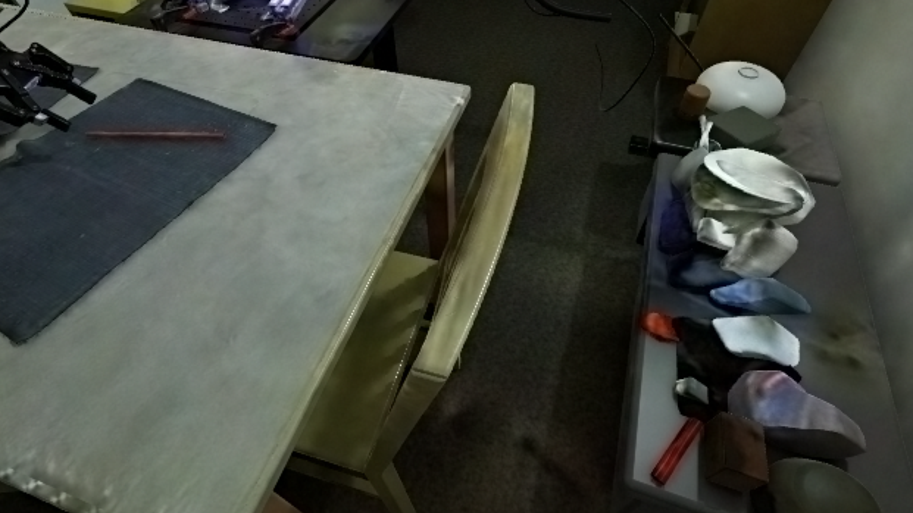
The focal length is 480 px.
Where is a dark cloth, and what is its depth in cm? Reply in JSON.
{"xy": [693, 332], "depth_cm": 85.9}
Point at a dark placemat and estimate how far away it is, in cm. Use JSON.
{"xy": [94, 196], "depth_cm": 69.4}
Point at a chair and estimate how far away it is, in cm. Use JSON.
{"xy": [368, 356], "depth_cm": 84.8}
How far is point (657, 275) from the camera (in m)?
0.954
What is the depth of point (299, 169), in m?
0.728
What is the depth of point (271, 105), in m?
0.837
